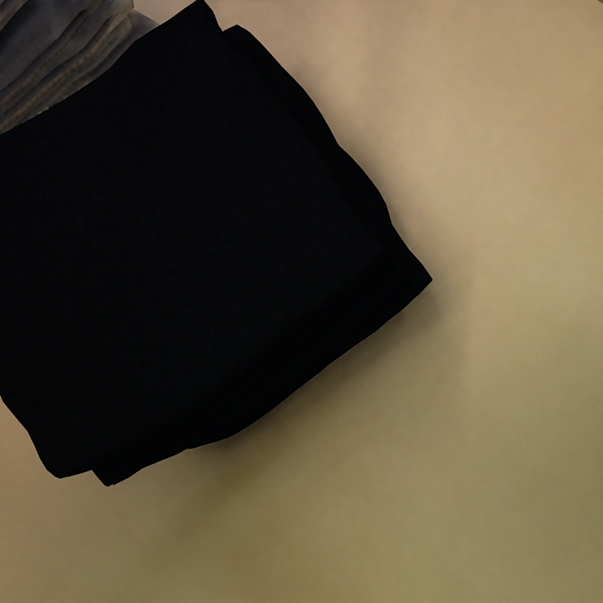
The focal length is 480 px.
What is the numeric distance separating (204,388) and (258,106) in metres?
0.121

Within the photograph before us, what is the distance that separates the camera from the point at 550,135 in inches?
10.33

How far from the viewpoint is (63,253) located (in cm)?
20.1

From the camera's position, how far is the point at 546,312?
24.4cm

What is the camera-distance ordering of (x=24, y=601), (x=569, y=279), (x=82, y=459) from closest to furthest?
(x=82, y=459) → (x=569, y=279) → (x=24, y=601)

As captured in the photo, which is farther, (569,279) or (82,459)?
(569,279)

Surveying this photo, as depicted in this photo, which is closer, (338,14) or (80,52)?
(80,52)

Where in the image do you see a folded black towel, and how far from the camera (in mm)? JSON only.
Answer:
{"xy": [161, 214], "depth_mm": 200}

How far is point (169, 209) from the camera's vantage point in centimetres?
20.0

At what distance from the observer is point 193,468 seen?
0.873ft

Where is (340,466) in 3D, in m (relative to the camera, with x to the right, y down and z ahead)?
(0.020, 0.085, 0.250)

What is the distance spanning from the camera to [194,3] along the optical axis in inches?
8.83

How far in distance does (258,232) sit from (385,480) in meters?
0.141

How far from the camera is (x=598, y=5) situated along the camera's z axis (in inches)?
10.72

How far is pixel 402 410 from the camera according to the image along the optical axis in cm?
24.9

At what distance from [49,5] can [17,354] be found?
197 mm

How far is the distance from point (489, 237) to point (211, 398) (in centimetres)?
16.9

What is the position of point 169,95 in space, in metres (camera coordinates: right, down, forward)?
(-0.059, -0.093, 0.218)
